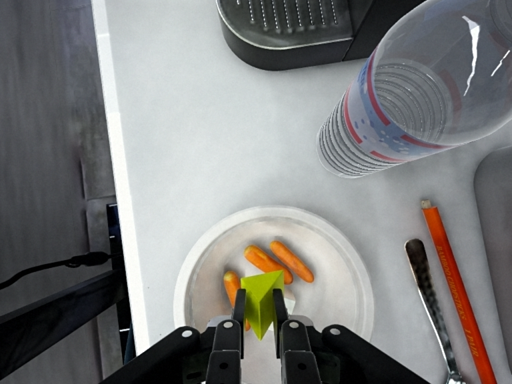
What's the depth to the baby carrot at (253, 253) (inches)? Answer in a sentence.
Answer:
The depth is 9 inches.
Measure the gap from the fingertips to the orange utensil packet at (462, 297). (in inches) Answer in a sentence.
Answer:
Distance is 8 inches.
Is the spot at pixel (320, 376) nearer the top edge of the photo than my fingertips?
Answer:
No.
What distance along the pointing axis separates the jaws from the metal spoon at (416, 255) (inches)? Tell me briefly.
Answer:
3 inches.
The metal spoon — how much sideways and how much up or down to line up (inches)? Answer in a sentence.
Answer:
Slide 6 inches right and 0 inches up.
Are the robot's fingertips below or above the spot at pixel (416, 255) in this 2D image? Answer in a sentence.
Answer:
In the 2D image, the robot's fingertips are below the spot at pixel (416, 255).
